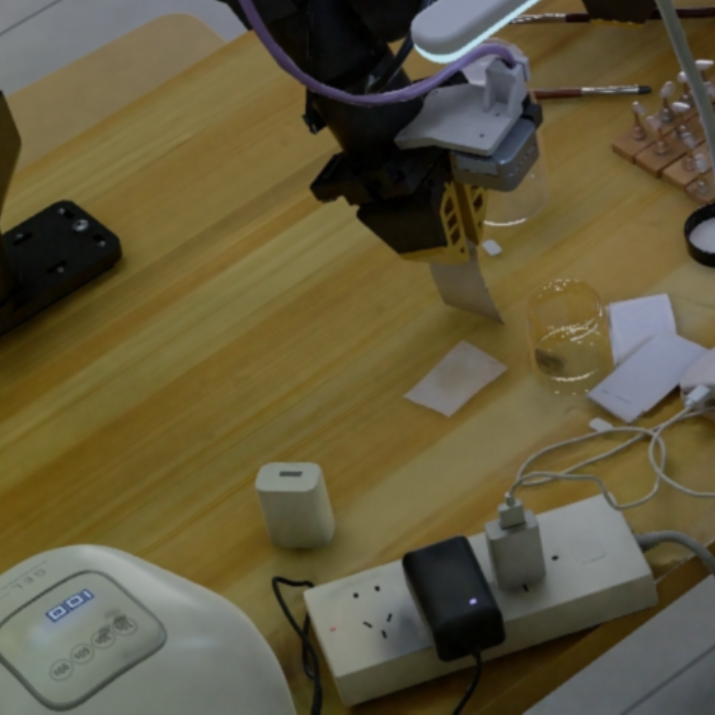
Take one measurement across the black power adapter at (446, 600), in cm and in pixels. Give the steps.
Real size ~ 4.3 cm
Endpoints: (418, 613), (487, 584)
Size in pixels = sqrt((487 - 418)**2 + (613 - 584)**2) = 75 px
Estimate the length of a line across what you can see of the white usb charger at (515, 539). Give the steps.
Real size ~ 3.0 cm
Endpoints: (487, 544), (540, 535)
Size in pixels = sqrt((540 - 487)**2 + (544 - 535)**2) = 54 px
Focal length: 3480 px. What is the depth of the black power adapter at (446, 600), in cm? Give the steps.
Depth = focal length * real size / size in pixels = 3480 * 4.3 / 75 = 199.5 cm
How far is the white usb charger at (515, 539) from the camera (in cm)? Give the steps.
Depth = focal length * real size / size in pixels = 3480 * 3.0 / 54 = 193.3 cm
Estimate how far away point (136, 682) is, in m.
1.856
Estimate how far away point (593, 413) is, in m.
2.096
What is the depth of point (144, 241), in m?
2.269
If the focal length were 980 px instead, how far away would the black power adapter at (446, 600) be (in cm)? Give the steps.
Depth = focal length * real size / size in pixels = 980 * 4.3 / 75 = 56.2 cm
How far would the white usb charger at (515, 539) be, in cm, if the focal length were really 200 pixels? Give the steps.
Depth = focal length * real size / size in pixels = 200 * 3.0 / 54 = 11.1 cm
